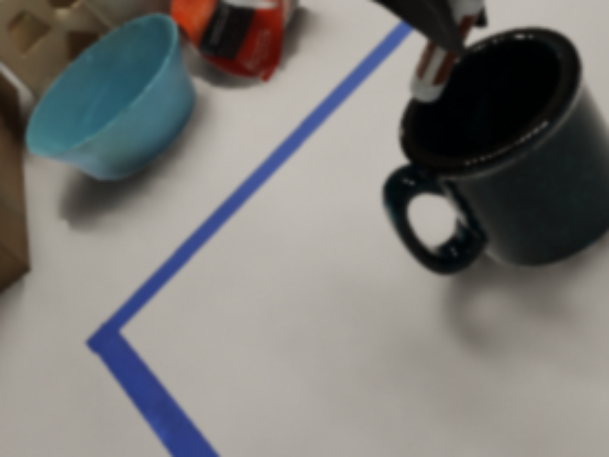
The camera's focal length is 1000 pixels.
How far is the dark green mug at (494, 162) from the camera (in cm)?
52.3
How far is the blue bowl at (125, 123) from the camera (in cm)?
88.5
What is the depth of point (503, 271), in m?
0.58
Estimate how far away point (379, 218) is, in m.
0.67
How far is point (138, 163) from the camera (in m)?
0.90
